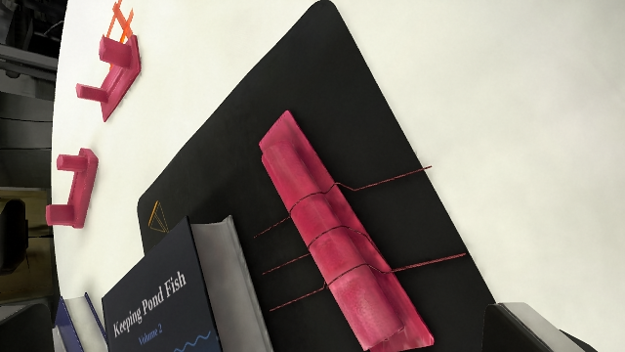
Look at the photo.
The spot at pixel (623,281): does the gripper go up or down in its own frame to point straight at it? It's down.
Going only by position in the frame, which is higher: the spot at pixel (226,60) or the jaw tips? The spot at pixel (226,60) is higher in the frame.
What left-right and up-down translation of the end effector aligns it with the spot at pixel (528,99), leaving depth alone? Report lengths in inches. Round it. I'd say 5 inches right and 2 inches up.
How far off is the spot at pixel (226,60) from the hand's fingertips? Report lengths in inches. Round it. The gap is 13 inches.
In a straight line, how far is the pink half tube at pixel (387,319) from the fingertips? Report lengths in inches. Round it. About 5 inches from the pink half tube.
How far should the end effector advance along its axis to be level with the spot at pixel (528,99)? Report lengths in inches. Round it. Close to 4 inches.
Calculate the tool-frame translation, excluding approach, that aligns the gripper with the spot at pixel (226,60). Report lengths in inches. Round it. Move 3 inches left and 4 inches up.
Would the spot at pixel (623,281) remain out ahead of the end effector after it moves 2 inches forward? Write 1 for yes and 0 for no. 1
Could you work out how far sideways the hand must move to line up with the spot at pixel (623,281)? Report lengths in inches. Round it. My estimate is 6 inches right.
